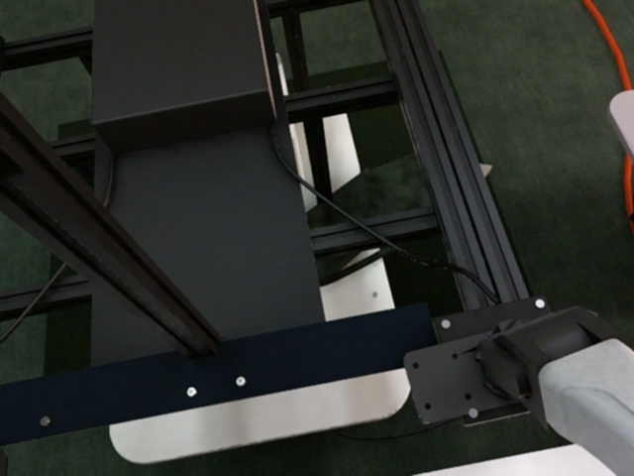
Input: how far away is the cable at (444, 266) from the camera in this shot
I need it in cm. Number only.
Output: 57.5
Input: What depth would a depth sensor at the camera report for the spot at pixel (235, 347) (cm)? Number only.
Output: 57.5
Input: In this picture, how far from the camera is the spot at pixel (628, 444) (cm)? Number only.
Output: 30.9
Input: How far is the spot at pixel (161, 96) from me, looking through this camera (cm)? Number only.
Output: 68.3
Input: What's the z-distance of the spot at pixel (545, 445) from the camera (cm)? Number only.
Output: 124.5
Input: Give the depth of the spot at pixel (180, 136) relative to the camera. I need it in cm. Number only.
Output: 72.1
